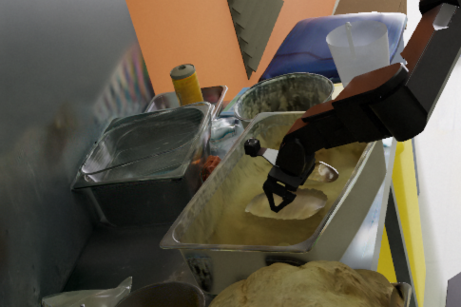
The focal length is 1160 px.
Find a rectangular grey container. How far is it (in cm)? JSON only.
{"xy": [176, 135], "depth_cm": 262.2}
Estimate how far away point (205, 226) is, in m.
2.337
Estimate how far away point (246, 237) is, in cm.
235.3
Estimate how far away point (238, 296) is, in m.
1.989
